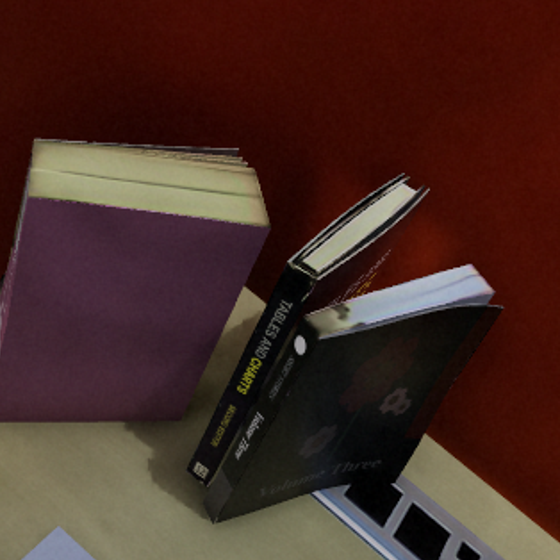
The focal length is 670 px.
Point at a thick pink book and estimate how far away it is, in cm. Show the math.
Position in the image: (107, 275)
Edge pixels: (0, 279), (240, 291)
Span in pixels = sqrt((240 - 0)^2 + (291 - 279)^2) = 240 px
True span ≈ 14.4 cm
Depth = focal length * true span / span in pixels = 670 * 14.4 / 240 = 40.2 cm
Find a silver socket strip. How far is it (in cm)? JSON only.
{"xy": [405, 519], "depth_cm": 50.9}
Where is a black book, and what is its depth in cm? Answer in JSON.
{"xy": [416, 334], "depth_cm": 40.0}
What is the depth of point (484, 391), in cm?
54.5
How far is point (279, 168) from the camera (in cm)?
56.4
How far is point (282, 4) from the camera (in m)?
0.503
